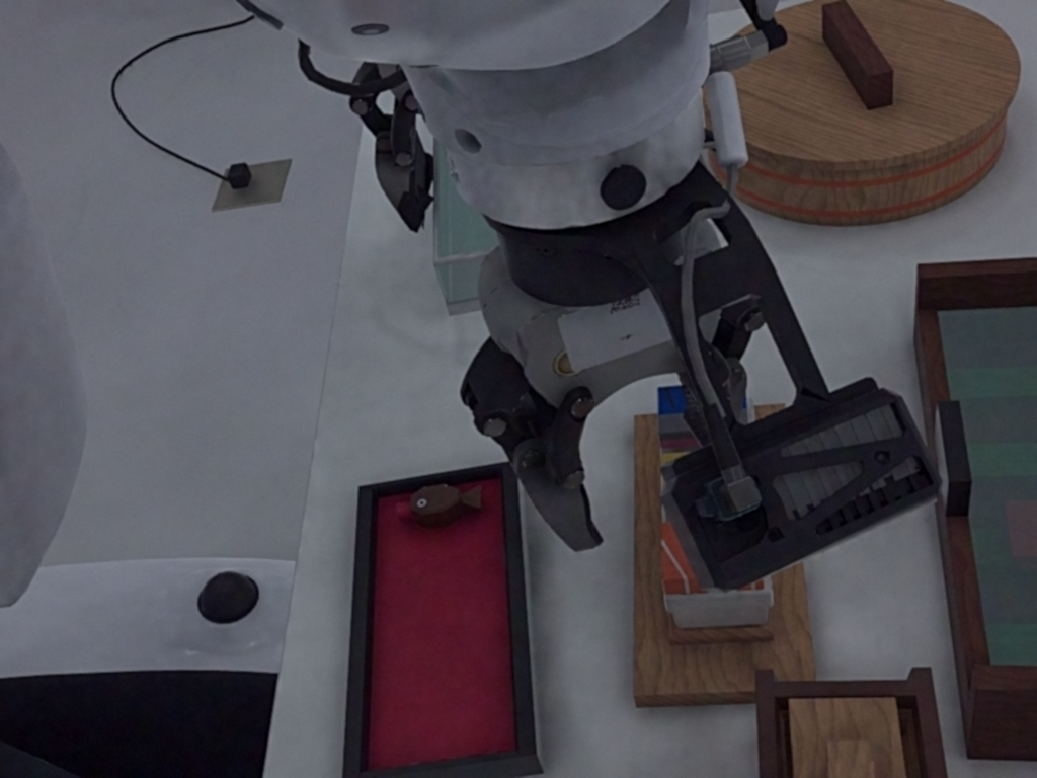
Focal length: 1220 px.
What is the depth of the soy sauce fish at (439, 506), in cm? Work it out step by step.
Physical span ~ 4.1 cm
Edges: (397, 513), (482, 499)
Apparent span = sqrt((482 - 397)**2 + (513 - 499)**2) = 86 px
Depth = focal length * physical span / apparent span = 1220 * 4.1 / 86 = 58.2 cm
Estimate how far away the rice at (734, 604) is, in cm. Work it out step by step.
Physical span ~ 4.0 cm
Edges: (673, 615), (772, 598)
Apparent span = sqrt((772 - 673)**2 + (615 - 598)**2) = 100 px
Depth = focal length * physical span / apparent span = 1220 * 4.0 / 100 = 48.8 cm
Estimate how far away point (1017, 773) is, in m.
0.449
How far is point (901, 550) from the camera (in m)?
0.525
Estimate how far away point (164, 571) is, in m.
1.044
